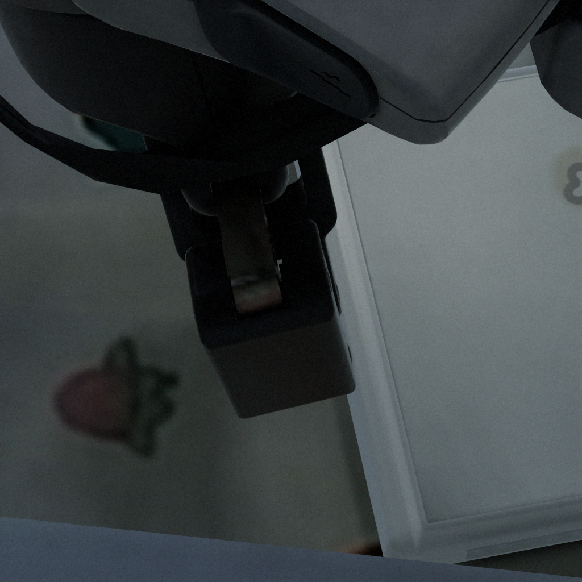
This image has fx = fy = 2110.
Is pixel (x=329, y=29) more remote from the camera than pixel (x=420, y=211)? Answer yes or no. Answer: No.
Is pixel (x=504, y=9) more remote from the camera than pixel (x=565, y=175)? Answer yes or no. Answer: No.
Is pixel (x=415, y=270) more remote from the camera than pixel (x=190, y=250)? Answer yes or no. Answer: Yes.
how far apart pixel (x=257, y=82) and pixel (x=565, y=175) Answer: ~8.0 inches.
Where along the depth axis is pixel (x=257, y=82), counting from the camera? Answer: ~15.5 inches.
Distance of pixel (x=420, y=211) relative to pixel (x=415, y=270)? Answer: ~0.7 inches.
